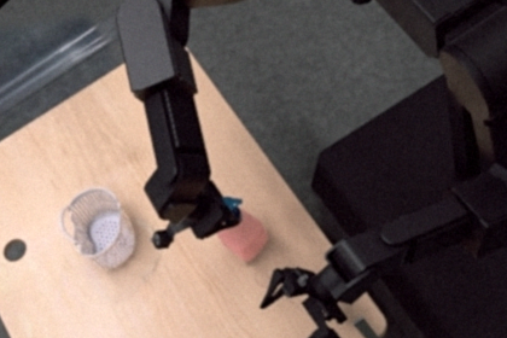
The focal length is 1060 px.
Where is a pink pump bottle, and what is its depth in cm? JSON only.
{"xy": [251, 231], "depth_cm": 186.8}
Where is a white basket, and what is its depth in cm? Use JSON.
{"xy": [98, 258], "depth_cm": 203.9}
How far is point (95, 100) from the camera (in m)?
2.211
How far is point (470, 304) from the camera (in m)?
2.148
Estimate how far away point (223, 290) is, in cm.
192.9
